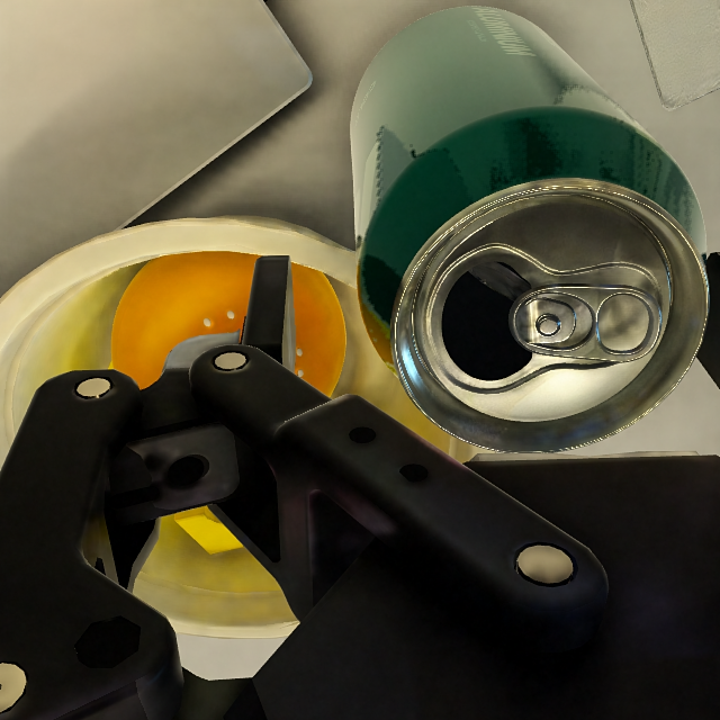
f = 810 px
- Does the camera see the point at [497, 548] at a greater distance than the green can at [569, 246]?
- no
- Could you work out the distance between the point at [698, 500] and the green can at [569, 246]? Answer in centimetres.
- ~5.1 centimetres
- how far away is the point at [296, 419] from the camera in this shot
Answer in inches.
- ~3.8 inches
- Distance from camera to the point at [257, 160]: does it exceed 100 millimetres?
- yes
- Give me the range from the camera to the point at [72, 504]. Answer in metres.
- ~0.090 metres
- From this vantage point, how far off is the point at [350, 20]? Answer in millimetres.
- ~224 millimetres
